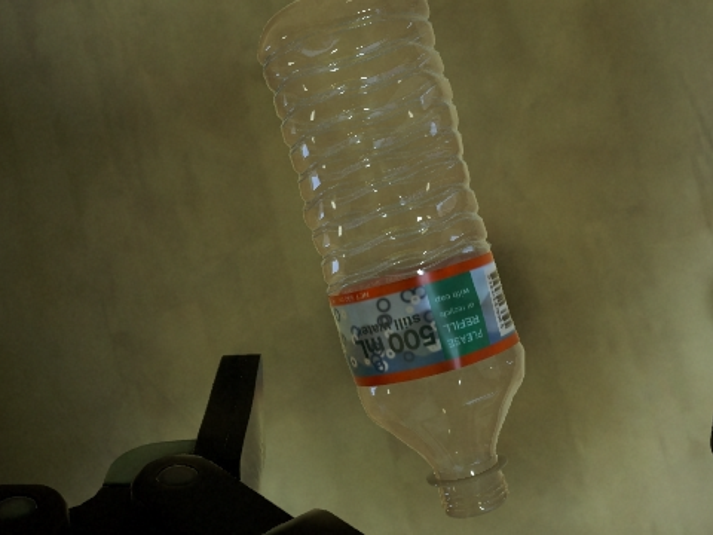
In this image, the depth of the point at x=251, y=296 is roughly 37.8 cm.
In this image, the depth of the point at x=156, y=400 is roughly 39.8 cm.
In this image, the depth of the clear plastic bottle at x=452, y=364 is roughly 29.2 cm.
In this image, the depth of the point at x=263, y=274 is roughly 37.5 cm.
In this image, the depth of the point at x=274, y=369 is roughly 37.8 cm.
